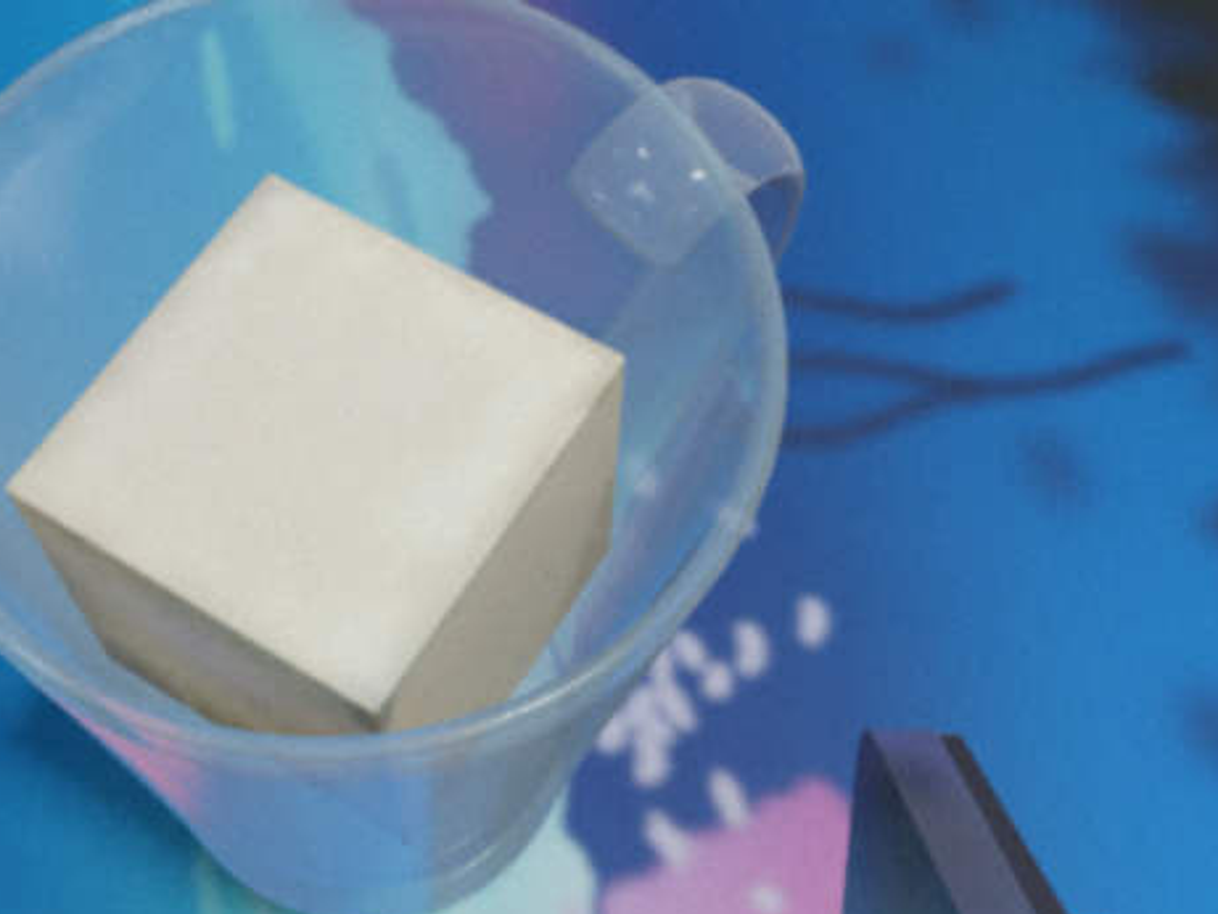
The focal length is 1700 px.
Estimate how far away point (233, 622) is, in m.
0.180
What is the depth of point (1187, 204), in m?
0.334
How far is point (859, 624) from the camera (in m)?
0.297
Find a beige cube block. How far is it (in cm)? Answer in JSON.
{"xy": [315, 357], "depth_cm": 19.3}
